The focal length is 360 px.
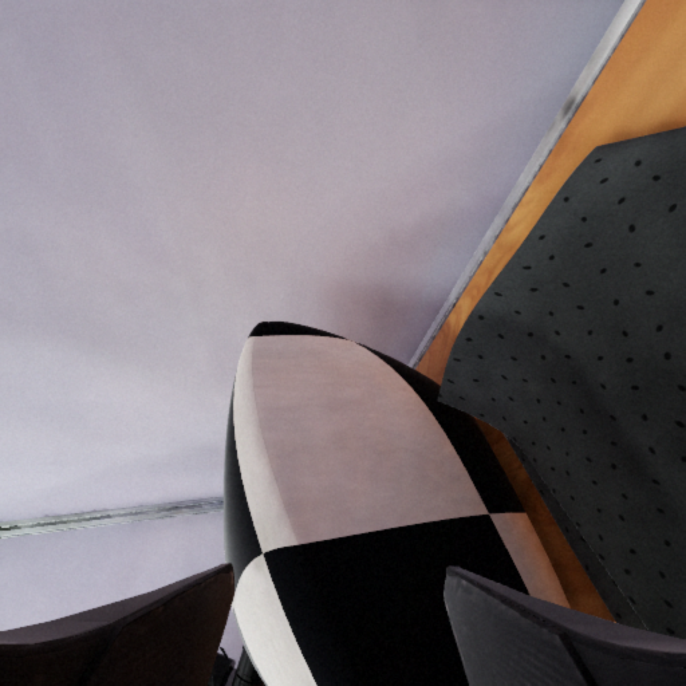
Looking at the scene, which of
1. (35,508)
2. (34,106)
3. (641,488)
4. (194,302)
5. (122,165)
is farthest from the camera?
(35,508)

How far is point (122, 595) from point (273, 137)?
0.97 metres

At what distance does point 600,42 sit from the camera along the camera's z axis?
0.20 meters

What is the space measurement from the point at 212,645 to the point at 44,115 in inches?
9.95

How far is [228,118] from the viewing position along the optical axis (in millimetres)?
203

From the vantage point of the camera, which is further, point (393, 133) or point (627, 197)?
point (393, 133)

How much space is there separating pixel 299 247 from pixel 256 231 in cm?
3.6

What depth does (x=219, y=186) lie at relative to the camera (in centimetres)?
23.6

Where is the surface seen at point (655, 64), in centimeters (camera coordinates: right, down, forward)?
(13.3, -11.8, 15.3)

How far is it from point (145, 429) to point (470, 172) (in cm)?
52.1

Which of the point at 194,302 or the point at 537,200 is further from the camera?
the point at 194,302

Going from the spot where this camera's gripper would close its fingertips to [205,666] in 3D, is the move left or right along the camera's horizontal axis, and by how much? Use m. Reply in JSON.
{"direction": "left", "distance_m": 0.033}

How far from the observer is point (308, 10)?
0.559ft

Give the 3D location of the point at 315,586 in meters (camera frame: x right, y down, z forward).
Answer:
(-0.012, 0.106, 0.157)

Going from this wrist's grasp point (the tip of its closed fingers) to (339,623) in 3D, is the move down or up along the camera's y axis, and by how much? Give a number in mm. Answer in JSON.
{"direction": "down", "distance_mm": 52}

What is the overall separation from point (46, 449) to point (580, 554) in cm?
65.3

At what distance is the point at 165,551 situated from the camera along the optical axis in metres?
0.83

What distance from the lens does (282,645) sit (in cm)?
16.9

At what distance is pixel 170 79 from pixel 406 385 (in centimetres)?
23.0

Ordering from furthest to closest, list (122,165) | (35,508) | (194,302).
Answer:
(35,508), (194,302), (122,165)

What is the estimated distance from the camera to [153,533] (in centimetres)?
84.3

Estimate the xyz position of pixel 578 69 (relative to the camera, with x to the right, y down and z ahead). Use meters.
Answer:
(0.137, -0.159, 0.209)

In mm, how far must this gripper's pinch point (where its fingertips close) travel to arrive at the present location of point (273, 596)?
90

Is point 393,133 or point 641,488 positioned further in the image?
point 393,133

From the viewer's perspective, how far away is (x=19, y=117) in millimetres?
188

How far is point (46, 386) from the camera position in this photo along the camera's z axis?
0.39 metres

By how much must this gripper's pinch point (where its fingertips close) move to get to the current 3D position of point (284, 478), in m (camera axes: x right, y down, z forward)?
(-0.030, 0.007, 0.080)
